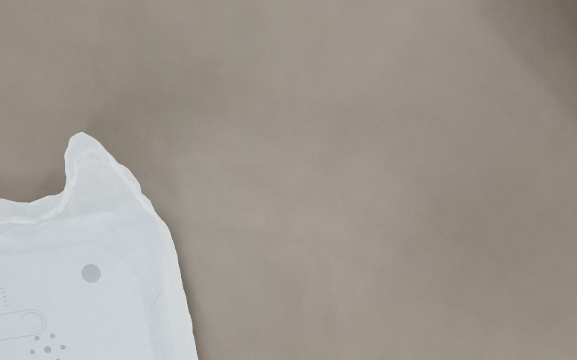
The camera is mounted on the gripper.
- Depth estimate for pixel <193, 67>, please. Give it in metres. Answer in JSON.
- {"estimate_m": 0.283}
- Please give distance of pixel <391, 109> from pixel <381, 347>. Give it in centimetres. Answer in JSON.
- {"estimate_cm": 9.7}
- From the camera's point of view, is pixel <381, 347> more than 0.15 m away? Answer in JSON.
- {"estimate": true}
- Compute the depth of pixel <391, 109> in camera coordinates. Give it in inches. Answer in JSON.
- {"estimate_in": 11.4}
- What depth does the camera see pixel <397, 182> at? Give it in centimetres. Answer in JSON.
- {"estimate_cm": 29.5}
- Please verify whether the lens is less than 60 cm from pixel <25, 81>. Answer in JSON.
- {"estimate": true}
